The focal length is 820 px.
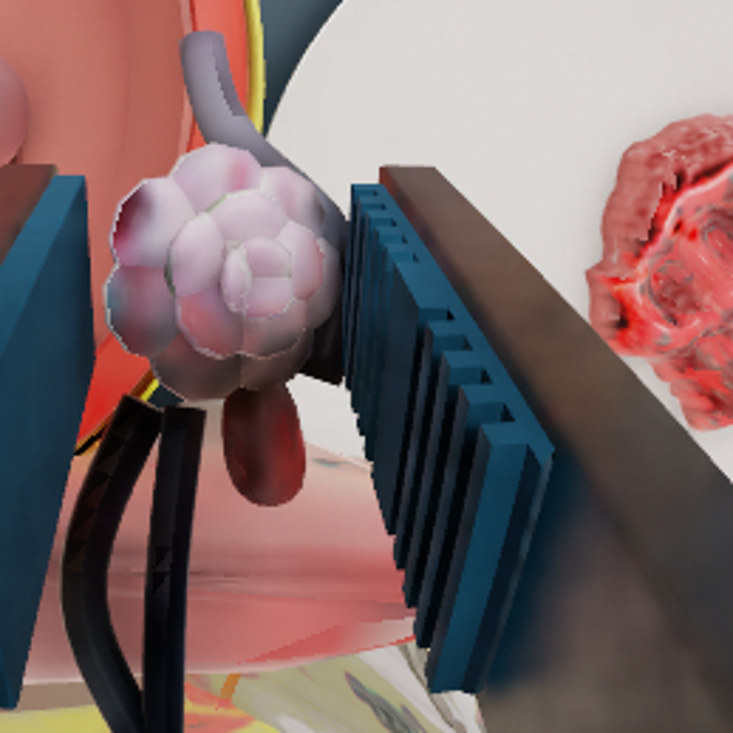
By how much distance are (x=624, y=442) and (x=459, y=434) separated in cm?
1.0

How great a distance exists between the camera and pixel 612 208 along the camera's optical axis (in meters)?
0.284

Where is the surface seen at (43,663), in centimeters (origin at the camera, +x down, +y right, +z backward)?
(4.3, -4.2, -10.3)

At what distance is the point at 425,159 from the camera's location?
0.893 ft

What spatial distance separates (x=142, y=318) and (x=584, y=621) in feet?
0.166

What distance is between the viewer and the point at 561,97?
277 millimetres

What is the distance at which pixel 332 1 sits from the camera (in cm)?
25.9

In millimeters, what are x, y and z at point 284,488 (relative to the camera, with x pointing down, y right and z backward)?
(13, -8, -87)

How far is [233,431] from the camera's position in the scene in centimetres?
8.5

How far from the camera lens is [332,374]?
0.086 m

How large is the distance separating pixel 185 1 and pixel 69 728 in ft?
0.546

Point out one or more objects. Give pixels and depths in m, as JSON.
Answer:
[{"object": "red meat", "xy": [708, 253], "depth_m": 0.275}]

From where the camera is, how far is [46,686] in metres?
0.181

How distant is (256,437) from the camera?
0.084 m
